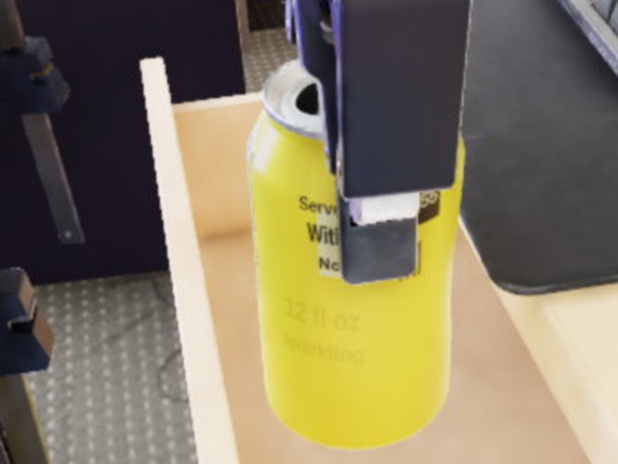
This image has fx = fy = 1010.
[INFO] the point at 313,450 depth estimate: 0.48 m
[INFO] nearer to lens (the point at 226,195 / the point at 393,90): the point at 393,90
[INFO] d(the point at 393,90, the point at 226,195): 0.40 m
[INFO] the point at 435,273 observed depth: 0.31 m
